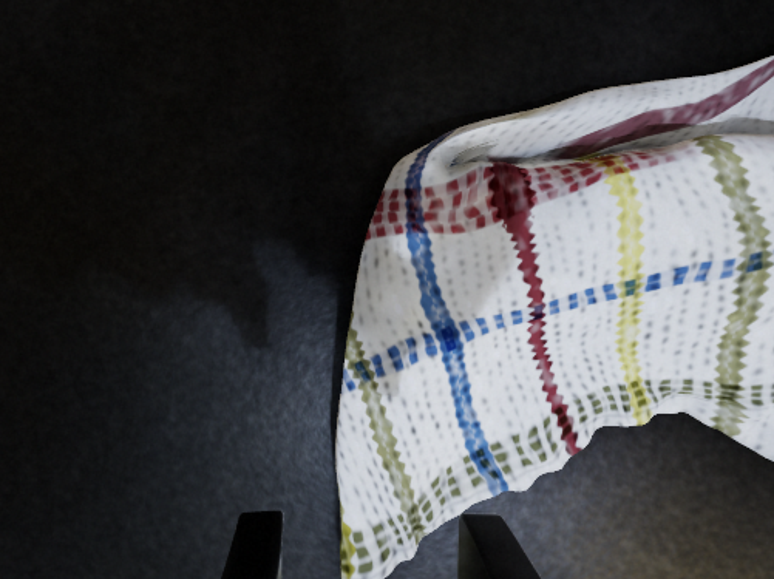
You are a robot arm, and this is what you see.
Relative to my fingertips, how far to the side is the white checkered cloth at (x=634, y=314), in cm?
Just about 8.4 centimeters to the right.
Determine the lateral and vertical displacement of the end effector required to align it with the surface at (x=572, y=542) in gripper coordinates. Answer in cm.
It's 7.8 centimeters to the right and 4.7 centimeters down in the gripper's frame.
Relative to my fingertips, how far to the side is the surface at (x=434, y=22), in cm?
Just about 3.0 centimeters to the right.
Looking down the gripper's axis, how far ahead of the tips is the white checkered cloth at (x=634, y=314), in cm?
4.8 centimeters in the pointing direction.
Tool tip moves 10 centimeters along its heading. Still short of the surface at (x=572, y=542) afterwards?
no
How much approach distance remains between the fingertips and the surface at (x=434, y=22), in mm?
Still 70 millimeters.
